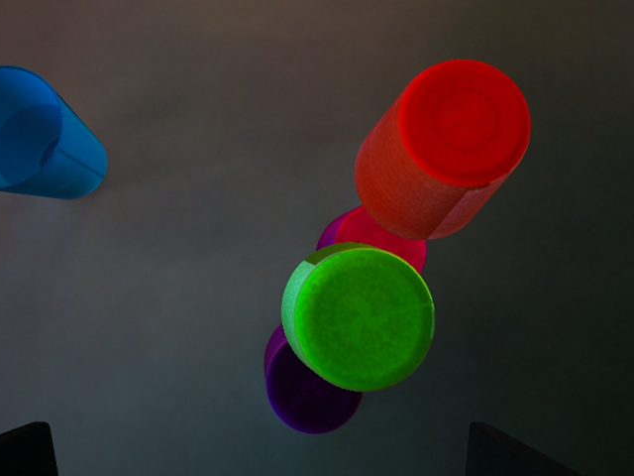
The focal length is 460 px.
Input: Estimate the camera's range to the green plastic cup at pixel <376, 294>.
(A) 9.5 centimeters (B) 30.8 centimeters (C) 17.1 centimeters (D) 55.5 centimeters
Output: C
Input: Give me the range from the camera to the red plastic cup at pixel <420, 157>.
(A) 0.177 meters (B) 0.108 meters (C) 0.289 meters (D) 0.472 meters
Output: A
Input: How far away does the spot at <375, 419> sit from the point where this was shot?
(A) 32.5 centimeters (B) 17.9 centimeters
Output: A
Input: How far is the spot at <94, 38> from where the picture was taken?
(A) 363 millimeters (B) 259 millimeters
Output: A
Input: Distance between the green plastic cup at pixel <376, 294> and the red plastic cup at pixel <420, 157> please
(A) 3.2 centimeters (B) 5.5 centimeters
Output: B
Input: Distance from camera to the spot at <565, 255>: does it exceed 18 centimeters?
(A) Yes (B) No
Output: A
